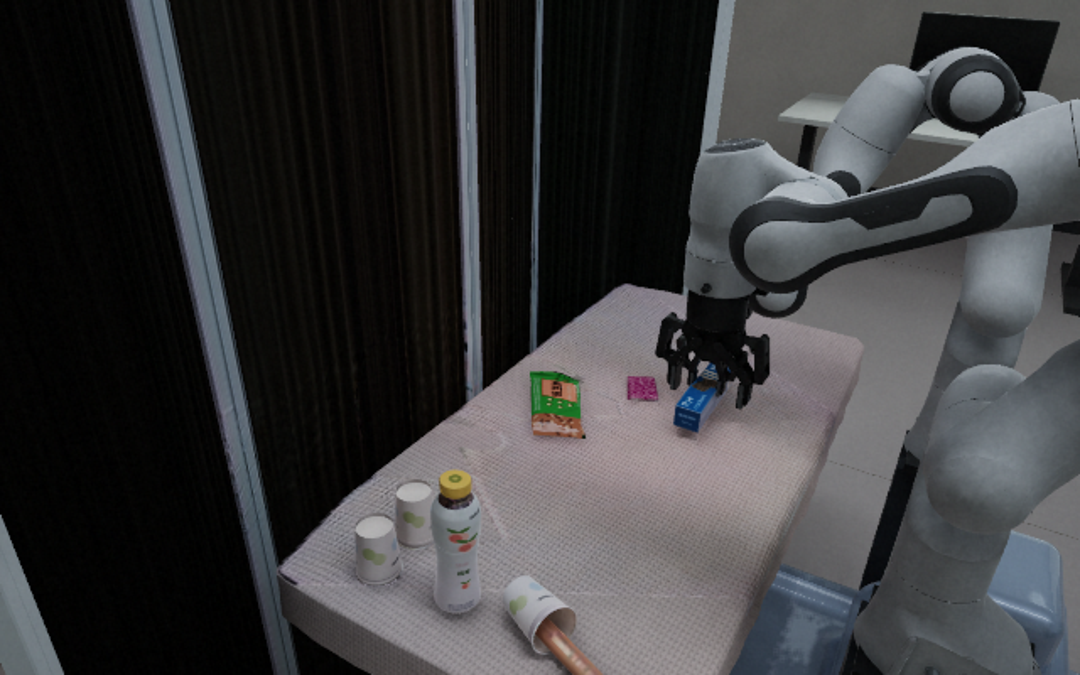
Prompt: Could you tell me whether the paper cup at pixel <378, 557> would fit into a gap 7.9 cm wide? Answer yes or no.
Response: Yes

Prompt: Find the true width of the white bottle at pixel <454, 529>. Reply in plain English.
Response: For the white bottle at pixel <454, 529>, the width is 6 cm.

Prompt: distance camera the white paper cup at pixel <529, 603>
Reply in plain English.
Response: Measured from the camera, the white paper cup at pixel <529, 603> is 102 cm away.

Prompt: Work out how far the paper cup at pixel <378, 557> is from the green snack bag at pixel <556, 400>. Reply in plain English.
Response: Straight-line distance, the paper cup at pixel <378, 557> to the green snack bag at pixel <556, 400>: 53 cm.

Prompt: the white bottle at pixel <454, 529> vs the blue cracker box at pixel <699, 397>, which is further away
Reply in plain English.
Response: For the white bottle at pixel <454, 529> versus the blue cracker box at pixel <699, 397>, the deeper object is the blue cracker box.

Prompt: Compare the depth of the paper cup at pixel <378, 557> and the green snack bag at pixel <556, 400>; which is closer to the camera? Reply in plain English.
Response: From the camera's viewpoint, the closer of the paper cup at pixel <378, 557> and the green snack bag at pixel <556, 400> is the paper cup.

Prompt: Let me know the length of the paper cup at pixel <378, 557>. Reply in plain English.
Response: The overall length of the paper cup at pixel <378, 557> works out to 10 cm.

